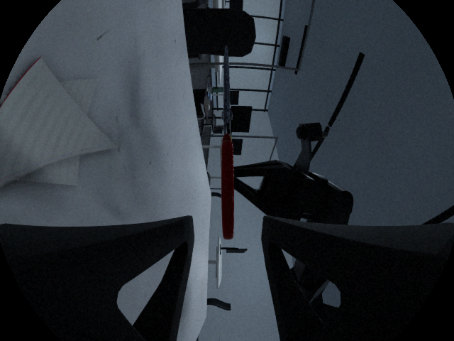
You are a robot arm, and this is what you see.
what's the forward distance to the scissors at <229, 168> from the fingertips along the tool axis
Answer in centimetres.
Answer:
5.7 cm.
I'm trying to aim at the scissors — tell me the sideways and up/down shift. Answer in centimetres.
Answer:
Right: 0.2 cm, up: 2.0 cm.
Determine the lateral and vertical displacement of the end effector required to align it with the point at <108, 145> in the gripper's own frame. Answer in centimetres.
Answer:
Left: 10.7 cm, up: 4.3 cm.
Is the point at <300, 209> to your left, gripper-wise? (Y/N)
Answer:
N.
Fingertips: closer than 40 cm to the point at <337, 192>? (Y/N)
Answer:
Y.
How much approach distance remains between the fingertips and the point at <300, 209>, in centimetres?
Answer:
9.4 cm.
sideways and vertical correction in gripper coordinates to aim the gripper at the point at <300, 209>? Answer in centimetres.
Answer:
Right: 8.7 cm, down: 3.6 cm.
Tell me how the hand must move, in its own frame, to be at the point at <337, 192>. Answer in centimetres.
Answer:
Right: 15.1 cm, down: 2.1 cm, forward: 10.8 cm.
